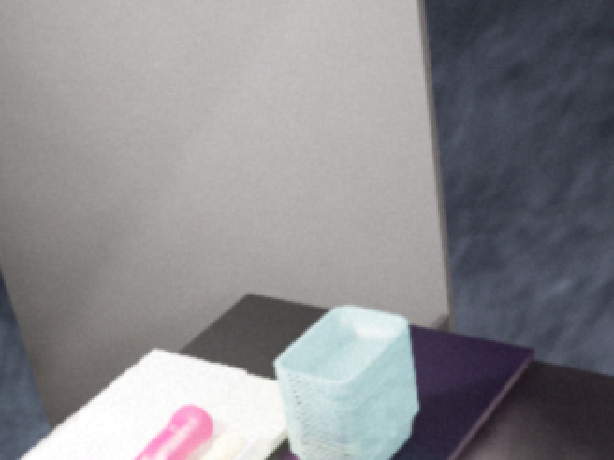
Give me the range from the camera to the point at (167, 270). (Unit: m) Use a full sentence.
Answer:
From the viewpoint of this photo, the point at (167, 270) is 3.37m away.
How far is the point at (240, 75) to the point at (163, 81)? (Unit: m) Use a full sentence.
Answer:
Between the point at (240, 75) and the point at (163, 81), the distance is 0.25m.
Depth difference? the point at (85, 227) vs. the point at (317, 53). (Unit: m) Use a full sentence.
Answer:
In this image, the point at (85, 227) is behind the point at (317, 53) by roughly 0.75m.
Report the depth value at the point at (317, 253). (Unit: m) Use a full sentence.
Answer:
In this image, the depth of the point at (317, 253) is roughly 3.02m.
Quick one: depth of the point at (240, 75)? (Unit: m) Tell me briefly.
Answer:
The scene depth at the point at (240, 75) is 2.89m.
What's the range from the camera to the point at (152, 161)? (Unit: m) Use a full sentence.
Answer:
Relative to the camera, the point at (152, 161) sits at a depth of 3.20m.
Depth to the point at (163, 81), please. (Unit: m) Use a full sentence.
Answer:
The estimated depth of the point at (163, 81) from the camera is 3.04m.
